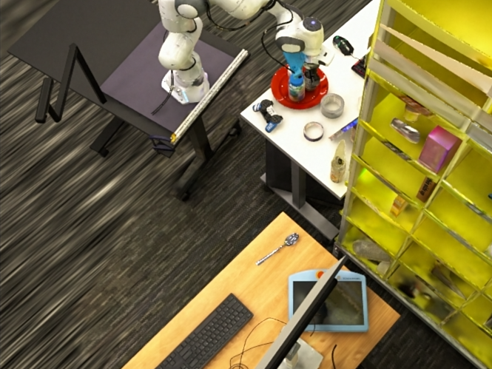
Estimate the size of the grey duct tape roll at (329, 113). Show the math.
Physical size: about 11.5 cm
Edges: (332, 93), (332, 119)
Size in pixels = 119 - 93 = 26 px
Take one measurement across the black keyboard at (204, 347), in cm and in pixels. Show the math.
Physical size: about 12.9 cm
Edges: (189, 333), (214, 357)
Size in pixels = sqrt((214 - 189)^2 + (357 - 333)^2) = 35 px
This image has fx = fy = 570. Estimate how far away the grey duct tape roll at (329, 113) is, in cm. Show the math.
Distance = focal length * physical size / size in pixels = 570 * 11.5 / 26 = 252.1 cm
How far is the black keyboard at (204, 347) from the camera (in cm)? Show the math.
Distance = focal length * physical size / size in pixels = 570 * 12.9 / 35 = 210.1 cm
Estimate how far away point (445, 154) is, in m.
1.521
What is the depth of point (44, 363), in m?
2.748
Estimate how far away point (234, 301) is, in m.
2.141
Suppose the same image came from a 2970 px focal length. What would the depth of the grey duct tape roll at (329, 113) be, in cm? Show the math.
Distance = focal length * physical size / size in pixels = 2970 * 11.5 / 26 = 1313.7 cm
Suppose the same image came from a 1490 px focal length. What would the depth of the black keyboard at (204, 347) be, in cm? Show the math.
Distance = focal length * physical size / size in pixels = 1490 * 12.9 / 35 = 549.2 cm
